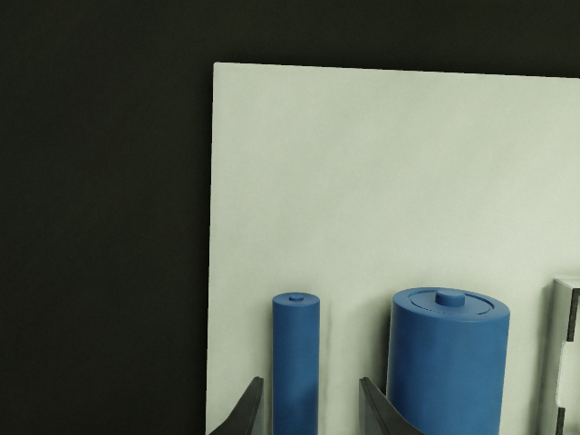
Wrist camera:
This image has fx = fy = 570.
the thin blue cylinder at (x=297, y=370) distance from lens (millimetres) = 171
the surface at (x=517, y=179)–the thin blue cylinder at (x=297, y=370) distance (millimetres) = 90
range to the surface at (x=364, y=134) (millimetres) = 176
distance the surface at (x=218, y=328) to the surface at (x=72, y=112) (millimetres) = 83
